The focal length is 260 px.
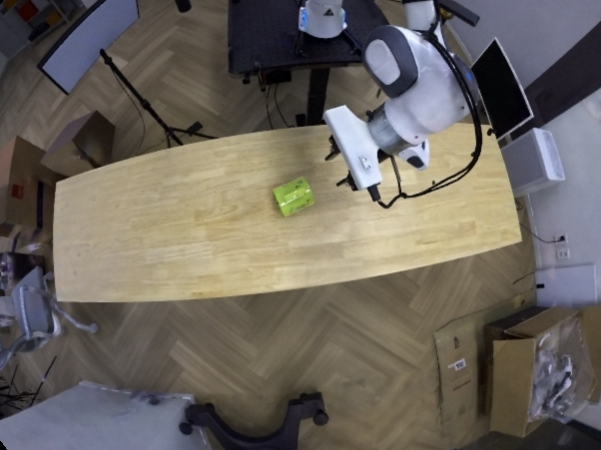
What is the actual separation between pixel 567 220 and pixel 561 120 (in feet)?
2.283

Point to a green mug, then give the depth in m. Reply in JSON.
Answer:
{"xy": [287, 197], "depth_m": 0.660}

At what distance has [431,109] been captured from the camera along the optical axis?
10.95 inches

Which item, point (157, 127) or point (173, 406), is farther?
point (157, 127)

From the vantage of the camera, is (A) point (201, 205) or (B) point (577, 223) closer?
(A) point (201, 205)

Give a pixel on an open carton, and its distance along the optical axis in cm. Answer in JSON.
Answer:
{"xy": [529, 370], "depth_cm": 87.2}

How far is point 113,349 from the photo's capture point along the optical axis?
130.8 centimetres

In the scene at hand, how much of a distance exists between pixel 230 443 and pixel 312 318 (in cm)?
89.2

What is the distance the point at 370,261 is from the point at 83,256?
1.034m

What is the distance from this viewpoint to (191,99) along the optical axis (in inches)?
62.82

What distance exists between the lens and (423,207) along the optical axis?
0.784m

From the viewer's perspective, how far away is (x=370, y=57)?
0.980ft

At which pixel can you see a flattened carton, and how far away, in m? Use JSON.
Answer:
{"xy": [461, 391], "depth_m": 1.292}

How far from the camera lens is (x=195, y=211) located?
0.767 meters

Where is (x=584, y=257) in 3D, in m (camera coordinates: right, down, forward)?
(1.908, 0.230, 0.965)

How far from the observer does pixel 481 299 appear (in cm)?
140.9

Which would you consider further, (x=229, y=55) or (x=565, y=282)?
(x=565, y=282)

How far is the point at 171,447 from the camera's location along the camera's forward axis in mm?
847

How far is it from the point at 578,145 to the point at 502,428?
190.9 cm

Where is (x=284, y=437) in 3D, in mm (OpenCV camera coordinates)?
(-94, 1129, 1048)

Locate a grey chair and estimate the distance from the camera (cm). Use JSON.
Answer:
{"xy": [41, 320], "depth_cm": 89.1}
